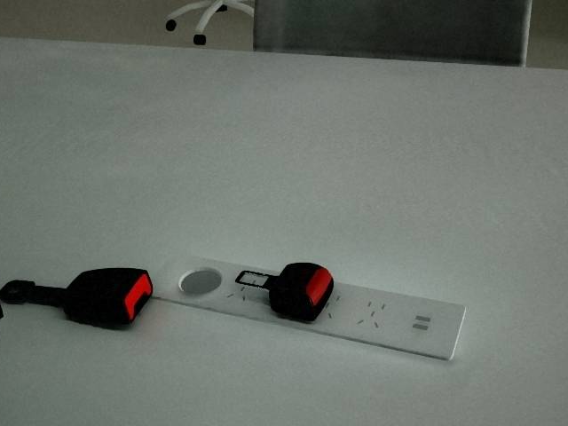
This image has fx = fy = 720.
Give me the range from the camera to the surface at (92, 316).
1: 0.65 meters
2: 1.38 meters
Answer: 1
Need depth of the surface at (278, 288) from the camera.
1: 0.26 meters
2: 0.98 meters
3: 0.63 meters
4: 0.40 meters
Answer: 3
How far back from the lens is the surface at (132, 343)?
1: 0.63 meters
2: 1.36 meters
Answer: 1
How far away from the viewer does the surface at (389, 248) sit?
1: 0.71 meters
2: 0.37 meters
Answer: 1
How far does the surface at (37, 161) lie from the point of view of this shot?
1: 0.95 meters
2: 1.42 meters
3: 2.14 meters
Answer: 1
how far is it the surface at (37, 161) to the surface at (132, 343)
1: 1.07 meters
2: 0.67 meters
3: 0.42 meters
4: 1.71 meters
Answer: 3
Taking 2 meters as the threshold, is the surface at (284, 215) beyond it from the camera?
1: No
2: Yes
Answer: 1
